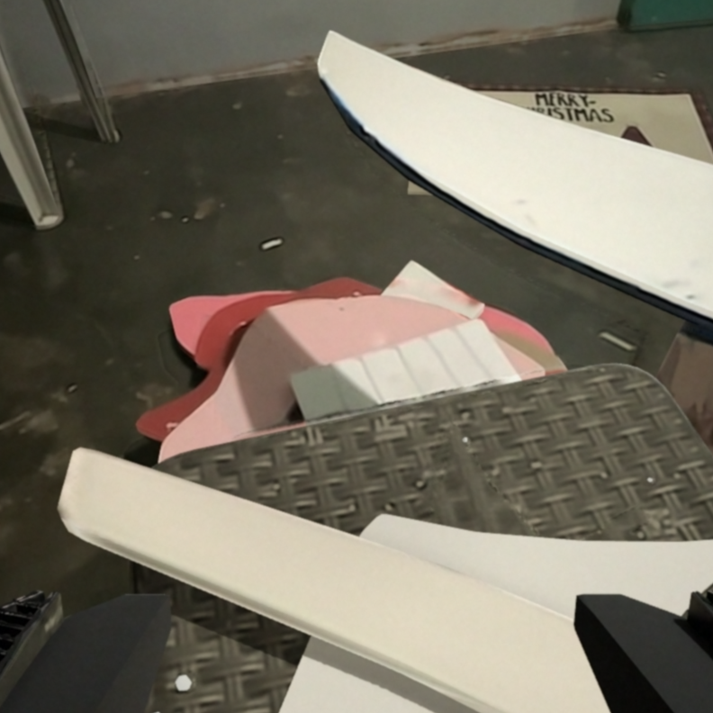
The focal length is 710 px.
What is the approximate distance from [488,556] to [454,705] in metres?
0.069

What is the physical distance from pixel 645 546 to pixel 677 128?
4.723ft

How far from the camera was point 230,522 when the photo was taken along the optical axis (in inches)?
12.31

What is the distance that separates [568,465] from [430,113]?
1.198 ft

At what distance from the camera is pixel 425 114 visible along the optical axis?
0.614m

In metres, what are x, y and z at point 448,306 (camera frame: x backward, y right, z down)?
(-1.035, 0.134, -0.071)

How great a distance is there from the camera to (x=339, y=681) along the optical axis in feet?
0.923

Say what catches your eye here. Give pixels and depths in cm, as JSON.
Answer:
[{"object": "white foam bar", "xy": [538, 689], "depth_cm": 26.8}, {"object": "long white curved board", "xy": [477, 158], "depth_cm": 56.4}]

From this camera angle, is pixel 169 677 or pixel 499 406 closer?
pixel 169 677

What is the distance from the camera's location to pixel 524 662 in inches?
10.81

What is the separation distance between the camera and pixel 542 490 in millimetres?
354

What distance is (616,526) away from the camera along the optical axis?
340 millimetres

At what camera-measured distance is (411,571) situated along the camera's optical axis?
0.299 metres

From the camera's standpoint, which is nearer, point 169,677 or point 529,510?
point 169,677

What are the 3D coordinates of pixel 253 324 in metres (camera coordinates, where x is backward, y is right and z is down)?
(-0.970, -0.141, -0.043)

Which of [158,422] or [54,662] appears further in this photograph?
[158,422]

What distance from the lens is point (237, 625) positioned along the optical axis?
0.303 m

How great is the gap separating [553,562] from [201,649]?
16.1 centimetres
